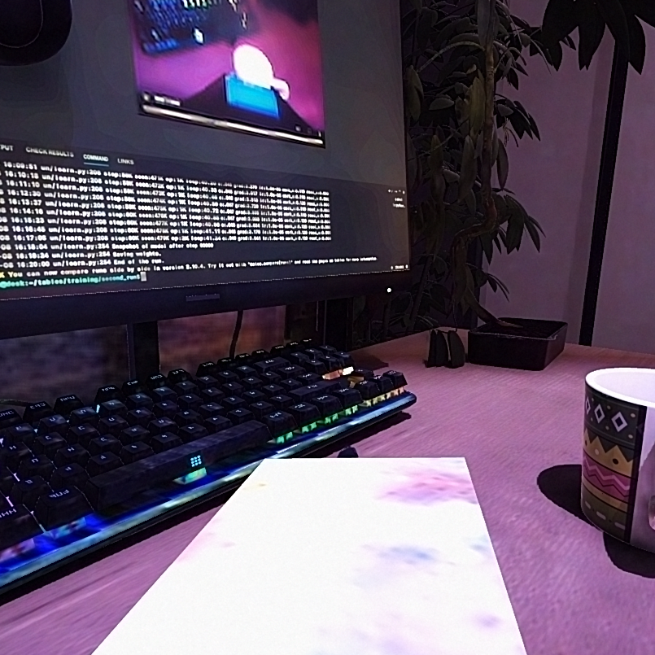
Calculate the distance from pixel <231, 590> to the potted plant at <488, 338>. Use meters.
0.566 meters
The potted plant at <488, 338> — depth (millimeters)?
631 millimeters
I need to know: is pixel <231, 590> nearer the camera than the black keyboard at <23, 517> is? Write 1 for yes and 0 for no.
1
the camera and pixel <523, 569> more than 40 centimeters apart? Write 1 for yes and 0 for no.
0
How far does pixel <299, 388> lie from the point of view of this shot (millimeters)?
394 millimeters
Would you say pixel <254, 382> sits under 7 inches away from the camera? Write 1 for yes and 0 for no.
0
